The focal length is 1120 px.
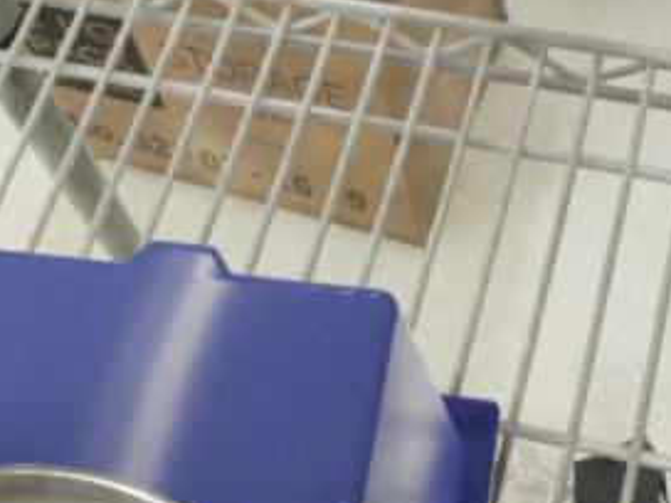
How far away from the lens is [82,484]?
0.158m

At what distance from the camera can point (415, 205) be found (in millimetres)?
1122

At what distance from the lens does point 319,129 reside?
1.054 metres

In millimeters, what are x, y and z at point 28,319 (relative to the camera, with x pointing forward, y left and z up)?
(246, 66, -15)

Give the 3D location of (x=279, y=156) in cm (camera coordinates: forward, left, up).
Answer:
(112.8, 5.4, 9.3)

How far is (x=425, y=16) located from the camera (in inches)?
16.64

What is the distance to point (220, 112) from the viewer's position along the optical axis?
1096mm

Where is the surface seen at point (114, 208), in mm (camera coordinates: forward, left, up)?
(633, 121, 23)

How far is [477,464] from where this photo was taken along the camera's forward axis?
34.2cm

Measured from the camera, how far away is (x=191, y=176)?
1.244m

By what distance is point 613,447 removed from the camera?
346 millimetres

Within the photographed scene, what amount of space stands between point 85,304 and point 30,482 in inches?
3.51

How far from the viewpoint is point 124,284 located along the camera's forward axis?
246mm
